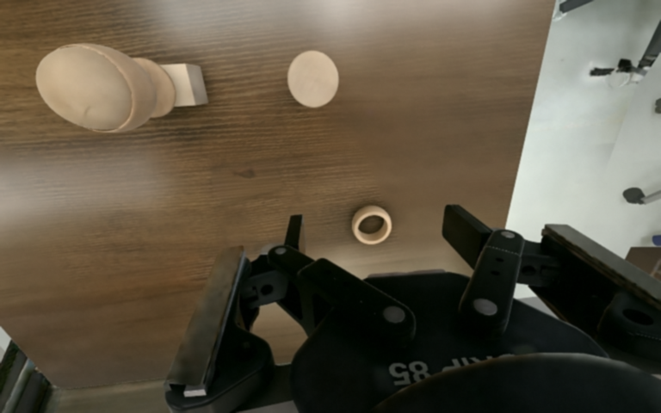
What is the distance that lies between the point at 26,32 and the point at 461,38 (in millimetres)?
351

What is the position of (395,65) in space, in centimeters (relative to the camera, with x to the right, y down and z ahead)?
(5.7, -12.4, 22.9)

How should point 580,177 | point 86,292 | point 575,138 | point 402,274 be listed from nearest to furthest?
point 402,274, point 86,292, point 575,138, point 580,177

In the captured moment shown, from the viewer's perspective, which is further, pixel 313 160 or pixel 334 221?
pixel 334 221

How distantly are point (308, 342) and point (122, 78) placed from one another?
17.0 centimetres

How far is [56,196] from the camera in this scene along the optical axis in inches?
10.25

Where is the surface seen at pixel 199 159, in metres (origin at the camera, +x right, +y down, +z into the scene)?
(-0.127, -0.046, 0.253)

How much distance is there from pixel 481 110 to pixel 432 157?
0.061 metres

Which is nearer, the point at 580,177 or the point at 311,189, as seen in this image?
the point at 311,189

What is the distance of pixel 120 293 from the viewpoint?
31.5cm

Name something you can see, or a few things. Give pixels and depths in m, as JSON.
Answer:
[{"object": "wooden arch block", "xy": [194, 86], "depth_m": 0.207}, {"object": "wooden egg cup", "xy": [158, 88], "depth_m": 0.193}, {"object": "wooden ring", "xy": [386, 232], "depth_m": 0.282}, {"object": "wooden cylinder", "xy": [318, 74], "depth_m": 0.148}]

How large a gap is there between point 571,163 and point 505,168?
1.096 metres

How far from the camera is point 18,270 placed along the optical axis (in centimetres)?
29.3

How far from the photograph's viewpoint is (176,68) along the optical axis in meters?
0.195

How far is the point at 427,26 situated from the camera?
21.8 centimetres

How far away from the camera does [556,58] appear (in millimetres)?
878

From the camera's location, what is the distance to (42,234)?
0.908 feet

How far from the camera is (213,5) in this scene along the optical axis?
20.4cm
